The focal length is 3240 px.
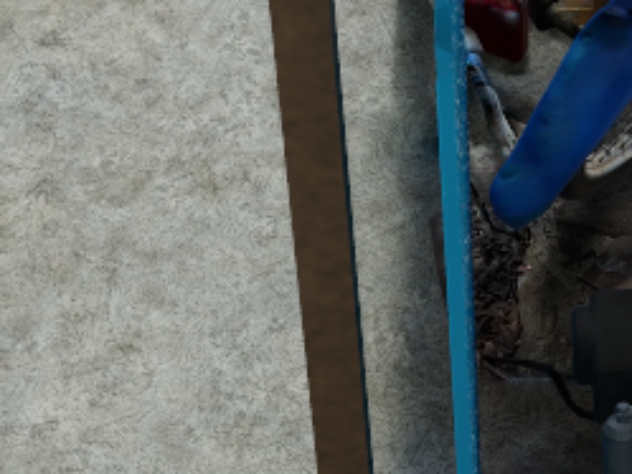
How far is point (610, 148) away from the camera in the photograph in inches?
203.07

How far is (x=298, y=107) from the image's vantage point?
3342mm

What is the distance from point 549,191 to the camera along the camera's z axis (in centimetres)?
490.3

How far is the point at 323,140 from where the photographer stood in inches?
132.85

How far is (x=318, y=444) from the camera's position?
373.0cm

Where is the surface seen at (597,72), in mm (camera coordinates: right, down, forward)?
(415, -243, 4767)

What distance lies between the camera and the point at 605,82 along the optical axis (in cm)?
476.8

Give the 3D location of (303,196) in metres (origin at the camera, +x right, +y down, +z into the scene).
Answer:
(-0.013, -0.043, 3.436)

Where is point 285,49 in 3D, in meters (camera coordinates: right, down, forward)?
(-0.031, -0.190, 3.283)

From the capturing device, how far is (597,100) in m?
4.782

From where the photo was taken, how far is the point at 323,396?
366.8 centimetres

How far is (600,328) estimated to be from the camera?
180.58 inches
